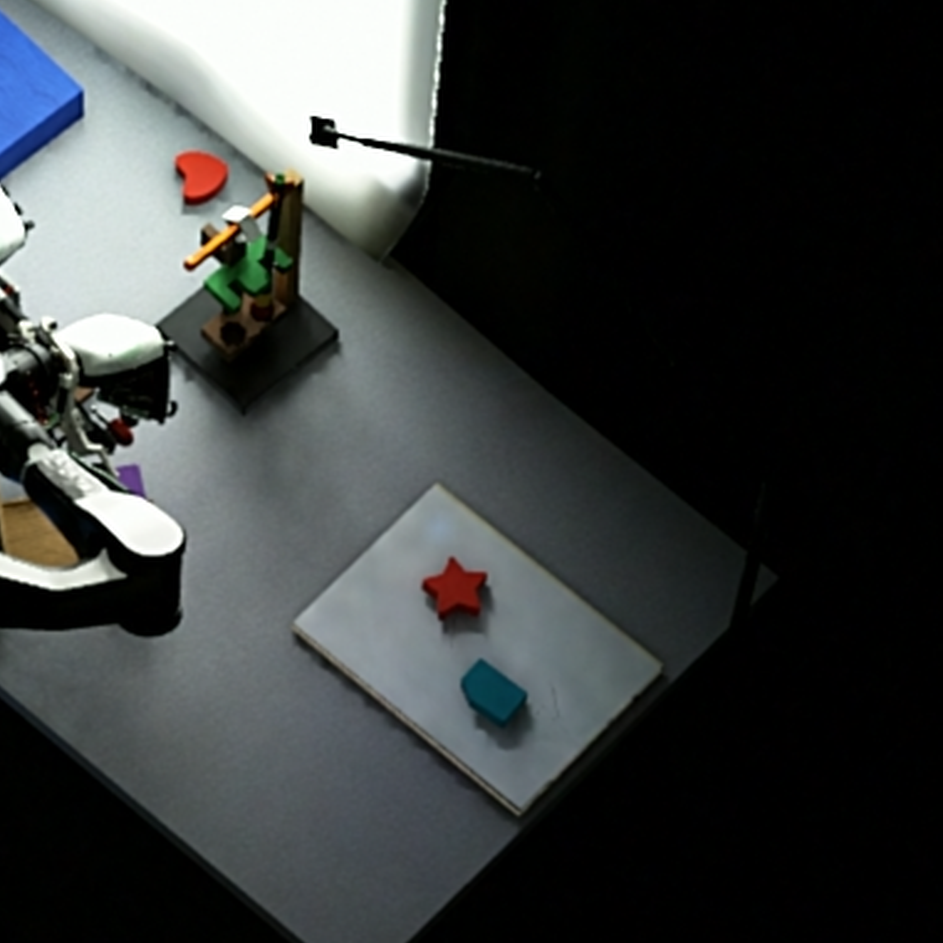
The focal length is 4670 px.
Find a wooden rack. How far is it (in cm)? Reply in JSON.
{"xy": [233, 285], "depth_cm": 449.9}
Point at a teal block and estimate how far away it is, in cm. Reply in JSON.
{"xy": [481, 694], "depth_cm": 441.6}
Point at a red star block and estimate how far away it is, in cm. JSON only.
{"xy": [454, 595], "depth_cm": 446.4}
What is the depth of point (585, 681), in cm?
444.1
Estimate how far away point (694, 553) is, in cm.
451.6
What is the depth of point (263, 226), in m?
4.685
